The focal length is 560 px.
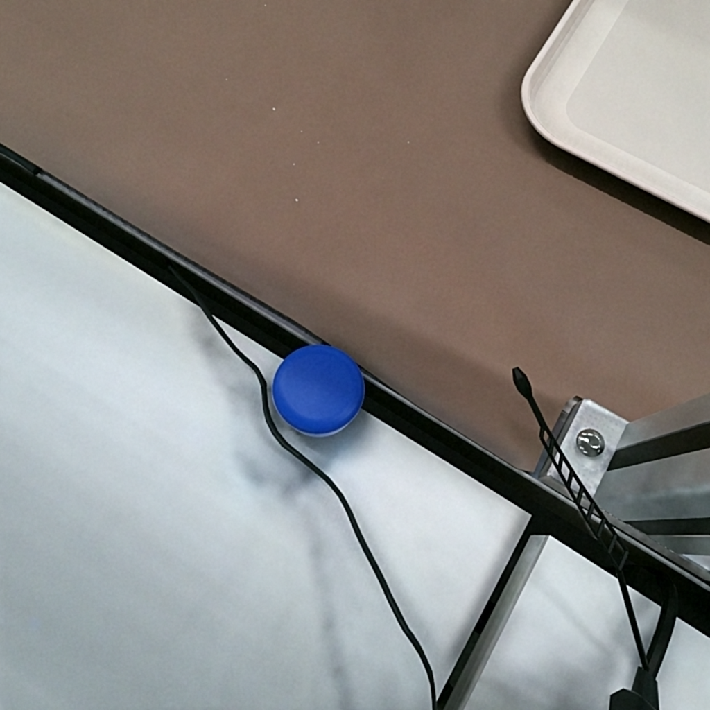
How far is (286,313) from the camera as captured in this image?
254 millimetres

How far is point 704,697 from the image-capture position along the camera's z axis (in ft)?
0.745

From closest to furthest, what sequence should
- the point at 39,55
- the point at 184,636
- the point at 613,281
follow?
1. the point at 184,636
2. the point at 613,281
3. the point at 39,55

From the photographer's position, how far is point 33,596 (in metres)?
0.225

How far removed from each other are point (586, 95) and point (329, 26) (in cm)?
14.7

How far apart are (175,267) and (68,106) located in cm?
10.0

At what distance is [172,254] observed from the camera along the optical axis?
0.268 meters

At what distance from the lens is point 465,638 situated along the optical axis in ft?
0.739

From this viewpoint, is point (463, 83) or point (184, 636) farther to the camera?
point (463, 83)

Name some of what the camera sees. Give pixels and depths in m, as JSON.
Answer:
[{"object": "blue cap", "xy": [320, 374], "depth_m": 0.234}]

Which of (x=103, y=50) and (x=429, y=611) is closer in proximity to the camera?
(x=429, y=611)

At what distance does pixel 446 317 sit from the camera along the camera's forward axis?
0.259 meters

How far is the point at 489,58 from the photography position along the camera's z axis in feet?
1.014

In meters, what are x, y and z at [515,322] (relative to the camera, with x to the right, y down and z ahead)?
(0.075, -0.015, 0.260)

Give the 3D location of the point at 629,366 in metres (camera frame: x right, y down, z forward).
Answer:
(0.125, 0.005, 0.254)

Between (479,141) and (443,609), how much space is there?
22.7 centimetres

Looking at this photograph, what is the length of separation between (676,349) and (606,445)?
0.064 m

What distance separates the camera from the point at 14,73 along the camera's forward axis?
0.294 metres
